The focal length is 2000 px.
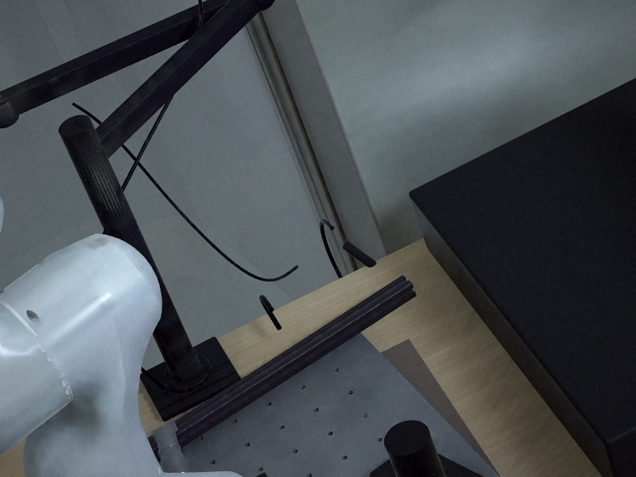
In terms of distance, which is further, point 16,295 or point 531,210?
point 531,210

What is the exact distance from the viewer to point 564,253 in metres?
2.026

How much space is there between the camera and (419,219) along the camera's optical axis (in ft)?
7.159

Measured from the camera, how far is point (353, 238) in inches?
113.58

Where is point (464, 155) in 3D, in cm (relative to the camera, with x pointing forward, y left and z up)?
(279.2, -20.6, 11.6)

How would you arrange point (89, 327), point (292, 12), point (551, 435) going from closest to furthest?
point (89, 327) < point (551, 435) < point (292, 12)

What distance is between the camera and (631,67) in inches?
113.90

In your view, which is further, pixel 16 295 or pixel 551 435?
pixel 551 435

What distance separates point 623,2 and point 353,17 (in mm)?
461

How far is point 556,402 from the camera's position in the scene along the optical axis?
1940 mm

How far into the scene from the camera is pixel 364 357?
2.107 metres

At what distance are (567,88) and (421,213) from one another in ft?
2.471

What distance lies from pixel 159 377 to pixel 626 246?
1.769 ft

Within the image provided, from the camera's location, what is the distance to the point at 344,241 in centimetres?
291.4

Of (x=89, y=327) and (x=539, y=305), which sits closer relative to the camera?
(x=89, y=327)

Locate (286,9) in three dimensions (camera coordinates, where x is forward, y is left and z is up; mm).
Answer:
(2579, 41, 296)

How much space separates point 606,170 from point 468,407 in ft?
0.968

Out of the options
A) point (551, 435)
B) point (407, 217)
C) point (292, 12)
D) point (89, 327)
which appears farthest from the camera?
point (407, 217)

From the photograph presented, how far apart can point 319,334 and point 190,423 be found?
170mm

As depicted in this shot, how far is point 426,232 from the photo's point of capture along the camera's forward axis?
2182mm

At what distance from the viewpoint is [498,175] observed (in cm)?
214.9

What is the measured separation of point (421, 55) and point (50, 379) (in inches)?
45.30

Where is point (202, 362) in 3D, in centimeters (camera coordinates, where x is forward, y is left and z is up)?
(218.4, 12.6, -13.5)
